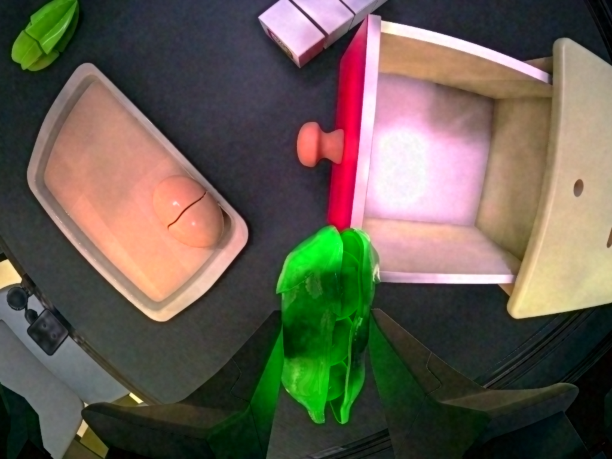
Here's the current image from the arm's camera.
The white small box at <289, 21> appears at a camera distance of 14.4 cm.
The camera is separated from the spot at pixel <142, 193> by 21.9 cm.
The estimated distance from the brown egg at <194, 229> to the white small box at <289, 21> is 14.5 cm.
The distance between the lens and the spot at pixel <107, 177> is 21.3 cm.
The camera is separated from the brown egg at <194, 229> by 18.6 cm.
